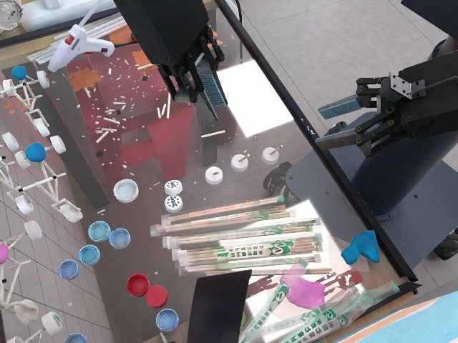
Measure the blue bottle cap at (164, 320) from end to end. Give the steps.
Real size ≈ 3.1 cm
Endpoints: (156, 320), (178, 320)
Size in the image = 178 − 156 = 22 px
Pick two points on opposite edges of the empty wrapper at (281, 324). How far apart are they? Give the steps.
Real size ≈ 12.0 cm
Endpoints: (242, 338), (323, 310)
Size in the image = √((323 − 242)² + (338 − 310)²) = 86 px
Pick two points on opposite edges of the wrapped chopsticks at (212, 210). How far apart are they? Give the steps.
Real size ≈ 20.9 cm
Endpoints: (161, 220), (285, 198)
Size in the image = √((285 − 161)² + (220 − 198)²) = 126 px
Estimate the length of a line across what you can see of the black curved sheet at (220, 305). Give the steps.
Real size ≈ 7.2 cm
Endpoints: (192, 302), (243, 309)
Size in the image = √((243 − 192)² + (309 − 302)²) = 51 px
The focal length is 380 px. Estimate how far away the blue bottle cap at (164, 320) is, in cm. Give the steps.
Depth = focal length × real size ÷ size in the image = 380 × 3.1 ÷ 22 = 53.5 cm
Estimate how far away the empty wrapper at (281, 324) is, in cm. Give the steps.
Depth = focal length × real size ÷ size in the image = 380 × 12.0 ÷ 86 = 53.0 cm
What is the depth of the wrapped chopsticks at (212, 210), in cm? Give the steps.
Depth = focal length × real size ÷ size in the image = 380 × 20.9 ÷ 126 = 63.0 cm
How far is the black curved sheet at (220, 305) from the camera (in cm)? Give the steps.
Depth = focal length × real size ÷ size in the image = 380 × 7.2 ÷ 51 = 53.6 cm
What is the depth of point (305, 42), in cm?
195.3
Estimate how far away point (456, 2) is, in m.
0.599
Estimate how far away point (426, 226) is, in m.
1.170
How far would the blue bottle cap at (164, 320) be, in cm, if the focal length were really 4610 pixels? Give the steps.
Depth = focal length × real size ÷ size in the image = 4610 × 3.1 ÷ 22 = 649.6 cm
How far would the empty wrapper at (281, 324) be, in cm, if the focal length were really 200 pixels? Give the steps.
Depth = focal length × real size ÷ size in the image = 200 × 12.0 ÷ 86 = 27.9 cm
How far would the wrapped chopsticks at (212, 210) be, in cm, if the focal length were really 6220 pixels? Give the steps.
Depth = focal length × real size ÷ size in the image = 6220 × 20.9 ÷ 126 = 1031.7 cm
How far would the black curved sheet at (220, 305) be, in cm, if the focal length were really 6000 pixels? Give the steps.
Depth = focal length × real size ÷ size in the image = 6000 × 7.2 ÷ 51 = 847.1 cm
